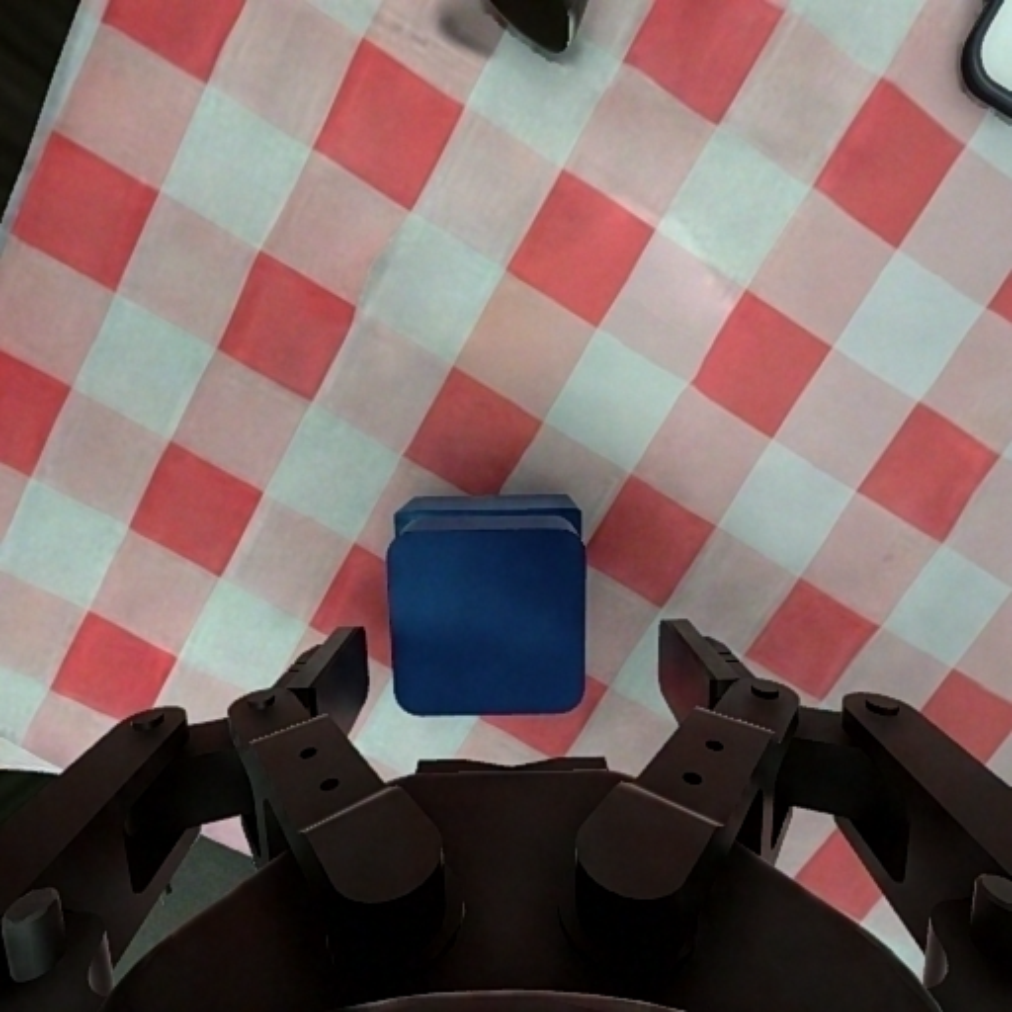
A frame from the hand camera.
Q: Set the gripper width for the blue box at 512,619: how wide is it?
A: 5.9 cm
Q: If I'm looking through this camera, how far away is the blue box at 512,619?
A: 15.7 cm
